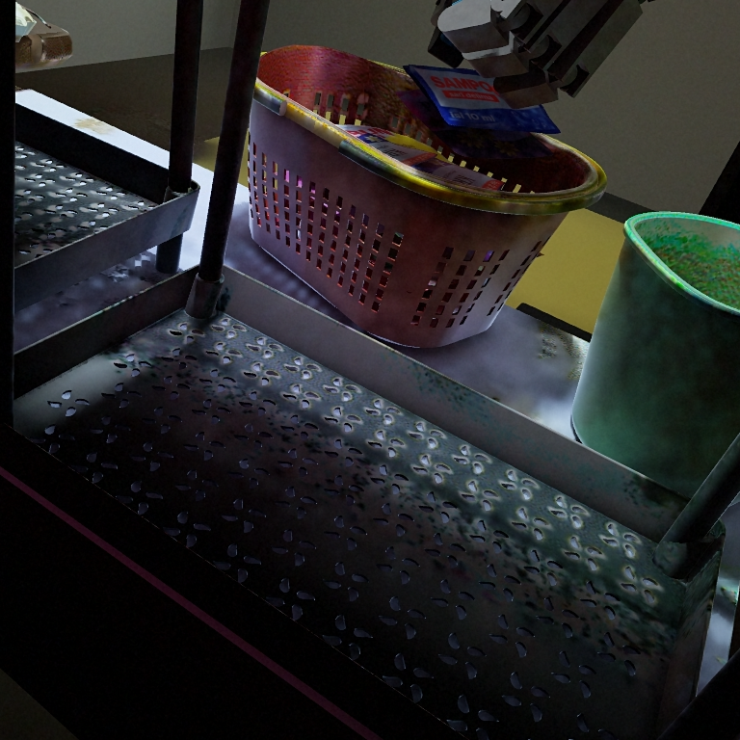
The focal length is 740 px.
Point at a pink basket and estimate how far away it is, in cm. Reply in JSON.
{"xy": [369, 171], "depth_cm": 46.1}
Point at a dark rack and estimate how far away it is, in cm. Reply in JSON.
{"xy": [534, 456], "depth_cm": 43.1}
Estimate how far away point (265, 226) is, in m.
0.582
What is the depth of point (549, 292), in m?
2.308
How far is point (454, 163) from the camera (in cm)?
60.8
